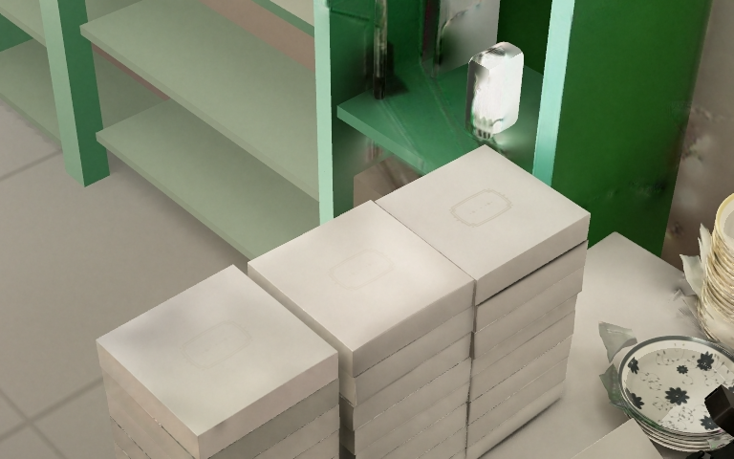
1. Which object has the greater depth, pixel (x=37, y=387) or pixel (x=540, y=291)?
pixel (x=37, y=387)
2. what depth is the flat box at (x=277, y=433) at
1.45 m
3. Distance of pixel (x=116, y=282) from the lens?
3.17 m
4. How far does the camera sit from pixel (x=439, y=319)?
1.54 m
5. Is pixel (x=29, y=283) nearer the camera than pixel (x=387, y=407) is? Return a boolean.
false
